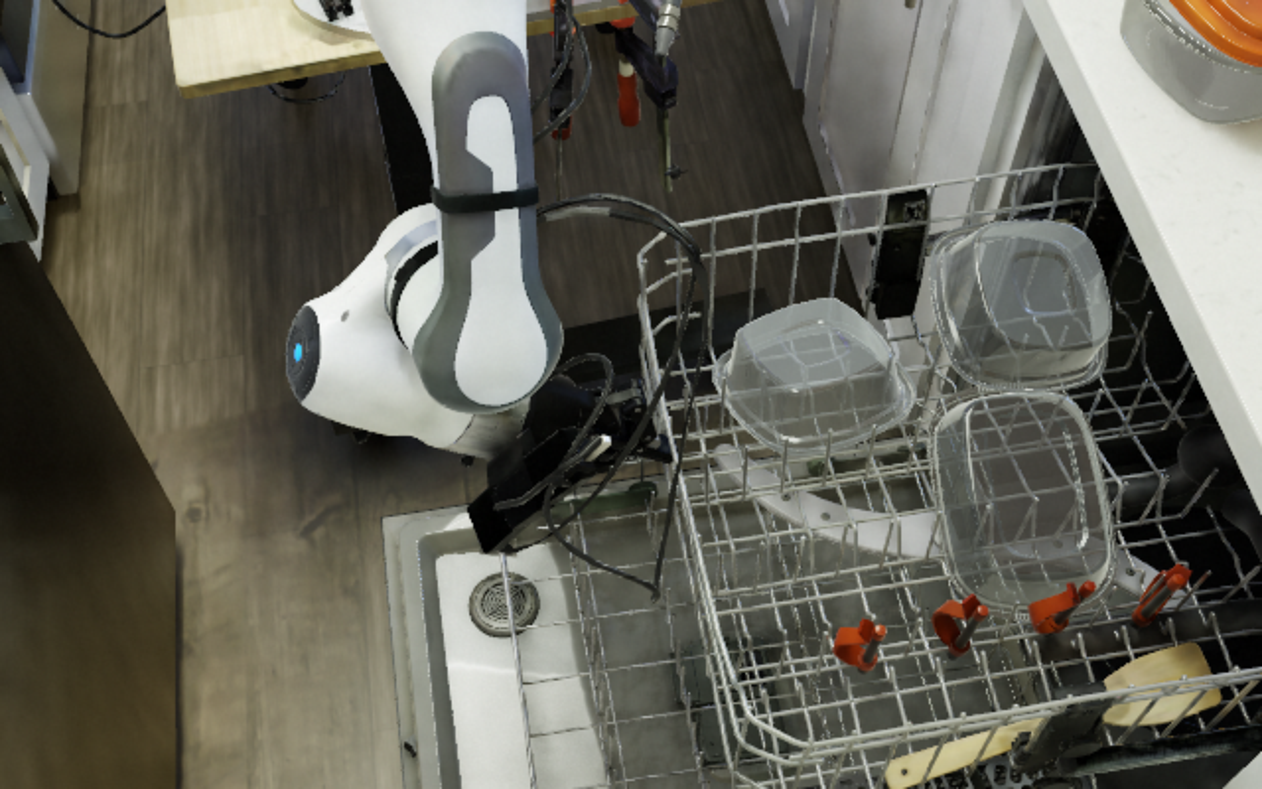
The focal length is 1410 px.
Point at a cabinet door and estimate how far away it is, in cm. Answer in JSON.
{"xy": [793, 44], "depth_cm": 216.6}
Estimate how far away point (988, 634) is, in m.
1.662
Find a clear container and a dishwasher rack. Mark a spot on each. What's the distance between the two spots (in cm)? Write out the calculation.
Clear container: pixel (839, 354), depth ≈ 132.9 cm
Dishwasher rack: pixel (1152, 622), depth ≈ 126.6 cm
Offset across the image ≈ 36.4 cm
Depth offset = 132.9 - 126.6 = 6.3 cm
Straight-line distance = sqrt(offset across the image^2 + depth offset^2) = sqrt(36.4^2 + 6.3^2) = 36.9 cm
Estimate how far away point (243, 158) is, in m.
2.304
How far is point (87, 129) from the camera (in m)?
2.344
